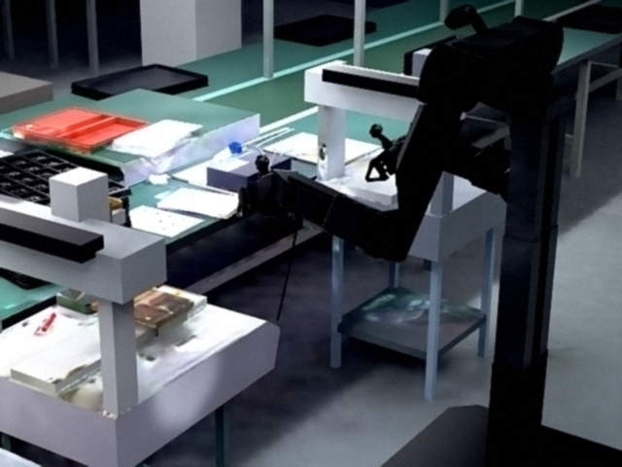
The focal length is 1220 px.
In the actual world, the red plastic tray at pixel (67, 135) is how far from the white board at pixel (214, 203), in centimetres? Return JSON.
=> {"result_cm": 62}
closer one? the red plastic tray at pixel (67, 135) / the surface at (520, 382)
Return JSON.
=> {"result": "surface at (520, 382)"}
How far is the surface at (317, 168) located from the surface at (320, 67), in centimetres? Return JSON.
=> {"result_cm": 33}
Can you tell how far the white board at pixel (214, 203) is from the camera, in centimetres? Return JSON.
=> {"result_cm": 366}
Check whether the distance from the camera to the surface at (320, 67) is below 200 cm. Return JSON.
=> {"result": false}
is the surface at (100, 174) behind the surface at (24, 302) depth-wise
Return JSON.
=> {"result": false}
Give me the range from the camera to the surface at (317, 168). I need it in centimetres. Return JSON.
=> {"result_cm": 388}
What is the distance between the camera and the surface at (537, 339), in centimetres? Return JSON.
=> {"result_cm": 293}
